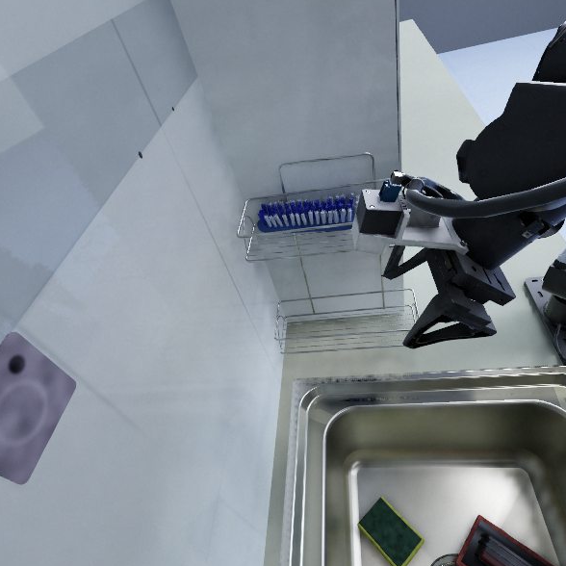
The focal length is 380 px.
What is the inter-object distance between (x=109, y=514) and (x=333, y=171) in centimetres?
47.9

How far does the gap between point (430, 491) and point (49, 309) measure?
75.0 cm

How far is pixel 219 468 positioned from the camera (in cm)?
42.0

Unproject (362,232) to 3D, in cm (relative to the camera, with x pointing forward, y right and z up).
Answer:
(30.8, 6.5, 4.2)

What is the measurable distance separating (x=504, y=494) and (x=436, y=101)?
1.300m

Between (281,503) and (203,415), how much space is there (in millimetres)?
274

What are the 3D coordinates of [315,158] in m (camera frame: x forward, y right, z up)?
(0.542, 0.047, 0.180)

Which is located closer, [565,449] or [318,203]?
[318,203]

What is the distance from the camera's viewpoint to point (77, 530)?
8.84 inches

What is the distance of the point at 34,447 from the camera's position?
0.202 m

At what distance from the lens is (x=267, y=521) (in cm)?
55.5

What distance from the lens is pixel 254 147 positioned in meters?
0.539

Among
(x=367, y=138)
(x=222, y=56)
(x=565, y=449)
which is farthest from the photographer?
(x=565, y=449)

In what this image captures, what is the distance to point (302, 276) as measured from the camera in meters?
0.715

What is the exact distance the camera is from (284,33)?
43.5cm

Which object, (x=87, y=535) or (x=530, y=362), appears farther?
(x=530, y=362)

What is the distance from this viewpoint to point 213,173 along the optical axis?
49.2 cm
